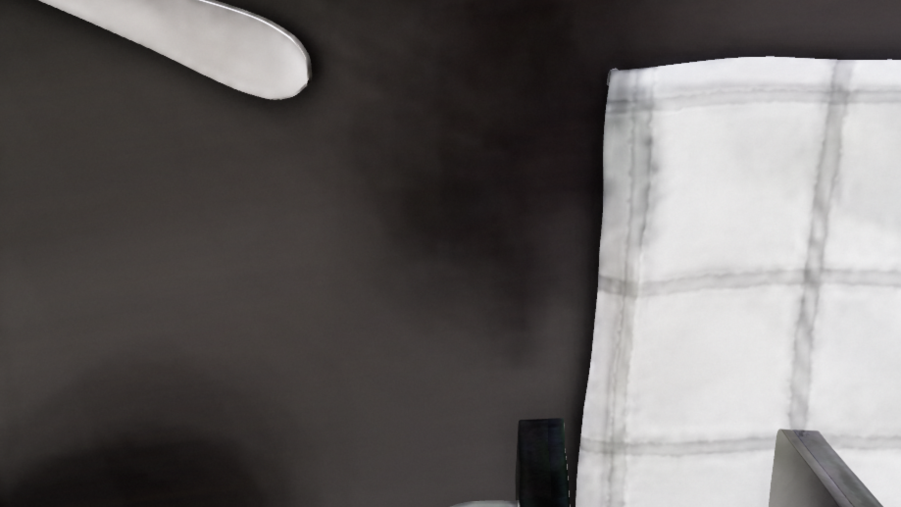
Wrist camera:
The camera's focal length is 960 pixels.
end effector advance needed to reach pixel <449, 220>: 34 mm
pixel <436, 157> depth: 186 mm
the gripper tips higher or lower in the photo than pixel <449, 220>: lower
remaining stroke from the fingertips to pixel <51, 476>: 37 mm
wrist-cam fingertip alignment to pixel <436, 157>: left by 40 mm and up by 51 mm
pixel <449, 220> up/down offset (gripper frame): up by 38 mm
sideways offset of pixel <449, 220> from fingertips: left by 38 mm
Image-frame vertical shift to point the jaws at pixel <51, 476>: down
